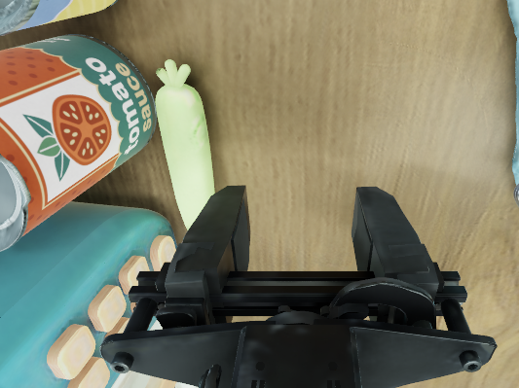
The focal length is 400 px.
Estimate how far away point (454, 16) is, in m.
0.152
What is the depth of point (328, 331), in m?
0.098
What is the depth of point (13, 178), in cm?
13.3
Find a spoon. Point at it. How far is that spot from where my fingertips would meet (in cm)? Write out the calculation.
Where the fingertips would meet: pixel (301, 214), depth ≈ 15.8 cm
Spoon: pixel (184, 124), depth ≈ 18.1 cm
Forward = object depth - fingertip depth = 18.1 - 15.8 = 2.3 cm
Right of the fingertips ≈ -5.4 cm
Down from the fingertips ≈ -4.0 cm
Total distance = √(forward² + right² + down²) = √(2.3² + (-5.4)² + (-4.0)²) = 7.1 cm
